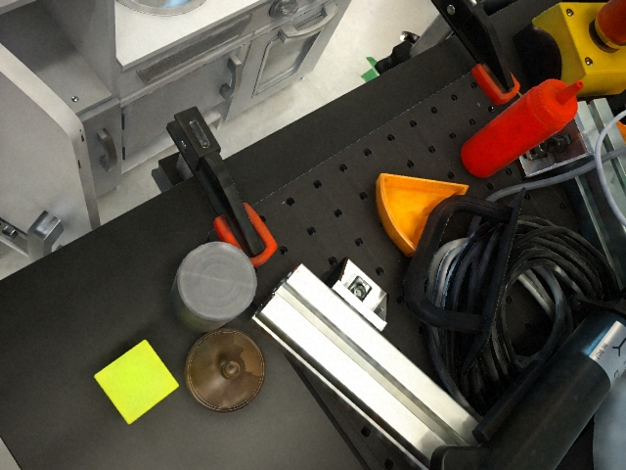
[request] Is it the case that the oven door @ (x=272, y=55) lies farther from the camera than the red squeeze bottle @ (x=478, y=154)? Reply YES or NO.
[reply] YES
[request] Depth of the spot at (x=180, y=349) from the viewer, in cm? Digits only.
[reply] 34.2
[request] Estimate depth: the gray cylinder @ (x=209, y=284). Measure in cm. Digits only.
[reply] 29.7
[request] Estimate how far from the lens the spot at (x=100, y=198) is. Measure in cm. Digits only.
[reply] 106.1
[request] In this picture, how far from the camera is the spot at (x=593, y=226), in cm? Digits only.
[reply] 44.4
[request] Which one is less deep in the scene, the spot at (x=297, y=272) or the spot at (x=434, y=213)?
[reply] spot at (x=297, y=272)
